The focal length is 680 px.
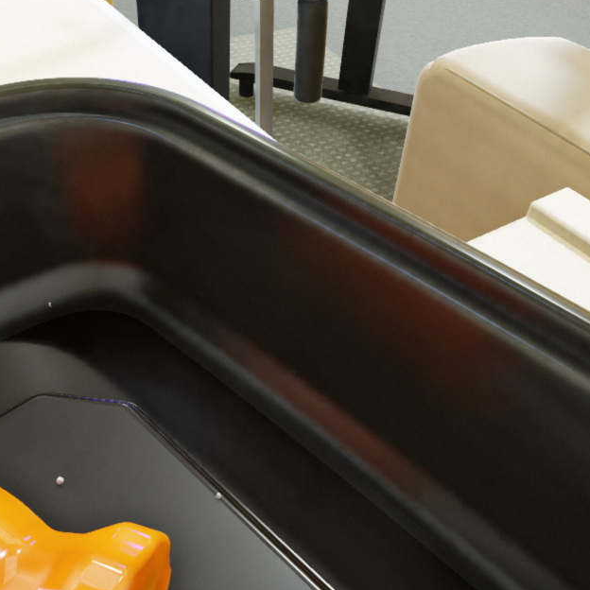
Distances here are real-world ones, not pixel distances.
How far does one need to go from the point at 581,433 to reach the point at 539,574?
1.08 inches

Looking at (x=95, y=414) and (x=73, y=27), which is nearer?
(x=95, y=414)

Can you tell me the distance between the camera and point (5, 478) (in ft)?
0.386

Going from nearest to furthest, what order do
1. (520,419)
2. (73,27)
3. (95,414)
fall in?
(520,419) → (95,414) → (73,27)

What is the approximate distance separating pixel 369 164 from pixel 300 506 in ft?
5.053

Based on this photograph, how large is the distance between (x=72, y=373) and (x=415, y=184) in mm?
315

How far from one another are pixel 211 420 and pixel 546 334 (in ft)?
0.215

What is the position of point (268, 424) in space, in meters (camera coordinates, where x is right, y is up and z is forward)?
(-0.005, -0.026, 0.134)

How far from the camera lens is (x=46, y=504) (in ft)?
0.376

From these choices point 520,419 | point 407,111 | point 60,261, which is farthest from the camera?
point 407,111

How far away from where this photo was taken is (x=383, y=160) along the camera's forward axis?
163.3 cm

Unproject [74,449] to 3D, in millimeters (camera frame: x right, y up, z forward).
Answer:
(-40, -28, 123)

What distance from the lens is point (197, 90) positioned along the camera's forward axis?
316 mm

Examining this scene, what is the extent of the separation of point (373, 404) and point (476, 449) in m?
0.020

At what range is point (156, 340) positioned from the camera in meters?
0.148

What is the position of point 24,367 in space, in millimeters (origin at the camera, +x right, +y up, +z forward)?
(-56, -15, 140)

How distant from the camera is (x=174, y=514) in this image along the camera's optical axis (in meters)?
0.115

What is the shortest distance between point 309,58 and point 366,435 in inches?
20.54

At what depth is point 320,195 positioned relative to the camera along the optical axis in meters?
0.123

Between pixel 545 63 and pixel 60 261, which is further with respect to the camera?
pixel 545 63

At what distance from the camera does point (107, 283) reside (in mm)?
158

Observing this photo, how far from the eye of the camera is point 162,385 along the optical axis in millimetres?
139

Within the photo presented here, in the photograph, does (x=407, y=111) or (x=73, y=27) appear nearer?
(x=73, y=27)
